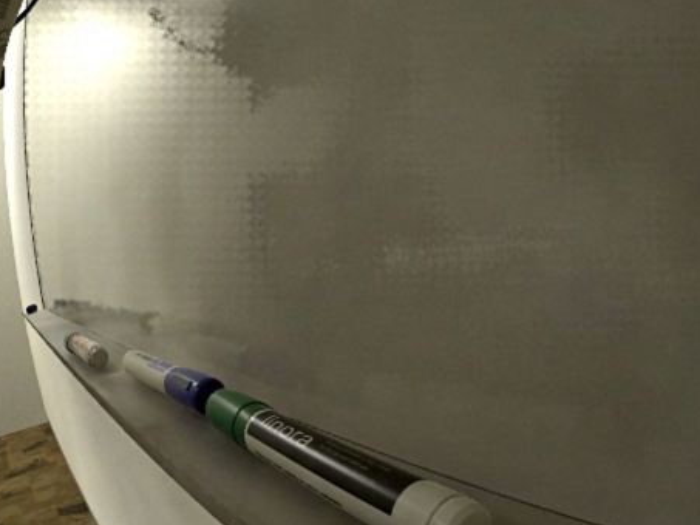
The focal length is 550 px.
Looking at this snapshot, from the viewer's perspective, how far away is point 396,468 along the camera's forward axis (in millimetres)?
119

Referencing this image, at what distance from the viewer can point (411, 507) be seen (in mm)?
103

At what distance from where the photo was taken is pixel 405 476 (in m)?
0.113

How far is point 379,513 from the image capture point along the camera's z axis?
0.109 m

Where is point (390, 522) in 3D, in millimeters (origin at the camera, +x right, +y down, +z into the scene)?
(7, 55, 106)

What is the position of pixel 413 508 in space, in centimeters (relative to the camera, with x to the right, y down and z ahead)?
(1.2, 5.0, 10.2)

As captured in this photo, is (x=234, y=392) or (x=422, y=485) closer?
(x=422, y=485)

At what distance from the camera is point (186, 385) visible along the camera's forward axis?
0.224 metres

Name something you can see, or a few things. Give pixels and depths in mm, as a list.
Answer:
- marker (2, 28): 238 mm

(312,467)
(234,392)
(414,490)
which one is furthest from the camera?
(234,392)

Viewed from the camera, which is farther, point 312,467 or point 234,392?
point 234,392

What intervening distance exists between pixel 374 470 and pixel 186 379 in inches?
5.26

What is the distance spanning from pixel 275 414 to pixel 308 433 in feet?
0.076

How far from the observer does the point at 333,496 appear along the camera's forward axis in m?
0.125

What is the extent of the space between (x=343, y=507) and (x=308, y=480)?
0.052 feet

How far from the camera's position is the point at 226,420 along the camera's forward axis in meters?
0.181

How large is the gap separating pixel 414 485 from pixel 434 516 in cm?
1.1

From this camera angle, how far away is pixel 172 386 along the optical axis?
238 millimetres
